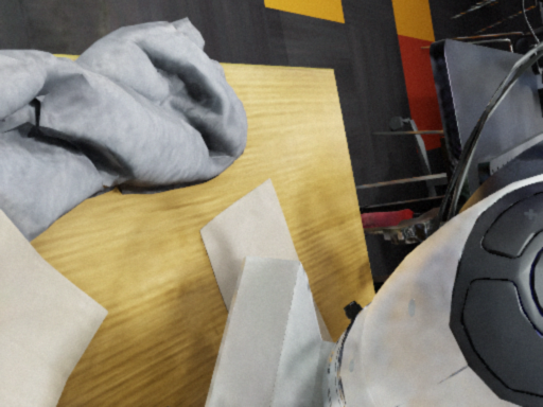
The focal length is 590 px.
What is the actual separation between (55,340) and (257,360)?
10.4 centimetres

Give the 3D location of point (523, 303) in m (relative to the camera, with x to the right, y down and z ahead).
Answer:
(0.068, 0.027, 0.160)

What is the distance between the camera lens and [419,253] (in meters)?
0.197

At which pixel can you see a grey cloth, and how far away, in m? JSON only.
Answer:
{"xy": [71, 151], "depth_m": 0.309}

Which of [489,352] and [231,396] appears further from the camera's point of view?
[231,396]

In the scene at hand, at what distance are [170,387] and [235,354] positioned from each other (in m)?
0.074

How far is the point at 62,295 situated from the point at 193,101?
0.507 feet

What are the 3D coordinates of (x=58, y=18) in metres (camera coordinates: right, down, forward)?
(-0.464, -0.403, 1.291)

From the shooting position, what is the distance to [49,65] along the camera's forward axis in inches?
11.29

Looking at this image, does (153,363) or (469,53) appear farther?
(469,53)

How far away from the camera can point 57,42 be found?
4.206ft

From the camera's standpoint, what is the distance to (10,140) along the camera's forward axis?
0.291m

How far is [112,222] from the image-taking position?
34.8 cm

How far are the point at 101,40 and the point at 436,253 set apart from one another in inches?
9.88

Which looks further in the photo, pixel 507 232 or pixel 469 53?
pixel 469 53

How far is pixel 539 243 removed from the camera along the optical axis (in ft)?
0.545

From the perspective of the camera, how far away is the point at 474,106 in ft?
2.184

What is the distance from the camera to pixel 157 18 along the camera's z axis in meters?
1.550
